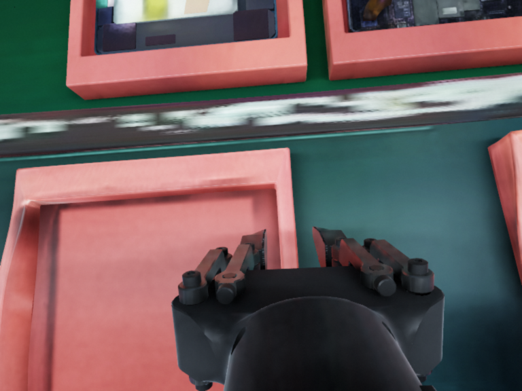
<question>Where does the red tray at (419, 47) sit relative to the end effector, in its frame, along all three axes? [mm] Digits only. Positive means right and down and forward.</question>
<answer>(107, -134, 79)</answer>
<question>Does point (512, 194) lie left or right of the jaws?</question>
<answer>right</answer>
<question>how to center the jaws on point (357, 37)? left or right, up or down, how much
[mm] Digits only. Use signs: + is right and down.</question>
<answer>(59, -143)</answer>
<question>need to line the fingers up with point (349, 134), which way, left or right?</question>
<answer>right</answer>
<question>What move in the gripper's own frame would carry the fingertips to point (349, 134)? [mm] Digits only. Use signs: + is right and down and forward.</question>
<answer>(54, -64, 83)</answer>
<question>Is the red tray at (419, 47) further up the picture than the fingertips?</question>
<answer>yes</answer>
